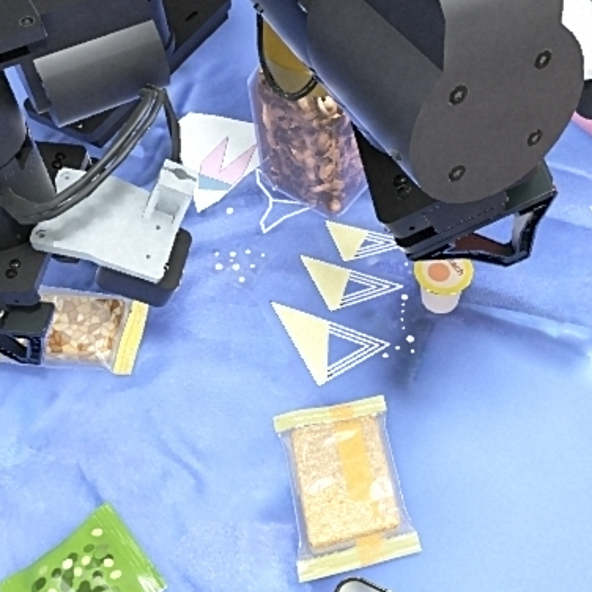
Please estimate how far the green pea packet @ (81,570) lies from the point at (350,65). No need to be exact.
Approximately 0.37 m

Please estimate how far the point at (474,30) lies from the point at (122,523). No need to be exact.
Approximately 0.41 m

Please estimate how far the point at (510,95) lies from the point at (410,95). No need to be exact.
Approximately 0.03 m

